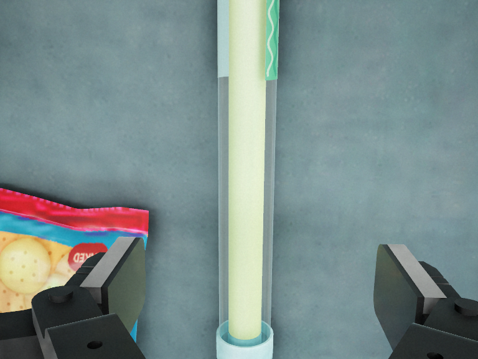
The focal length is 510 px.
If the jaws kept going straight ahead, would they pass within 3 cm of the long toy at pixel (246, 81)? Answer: no
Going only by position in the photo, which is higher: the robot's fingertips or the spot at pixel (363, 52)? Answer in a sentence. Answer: In the photo, the spot at pixel (363, 52) appears higher than the robot's fingertips.
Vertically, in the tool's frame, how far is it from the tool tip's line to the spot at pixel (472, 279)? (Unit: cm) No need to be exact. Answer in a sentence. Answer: Offset is 6 cm down.
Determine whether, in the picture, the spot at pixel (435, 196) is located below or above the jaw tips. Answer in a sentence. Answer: The spot at pixel (435, 196) appears above the jaw tips in the picture.
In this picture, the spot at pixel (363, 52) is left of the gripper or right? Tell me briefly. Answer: The spot at pixel (363, 52)? right.
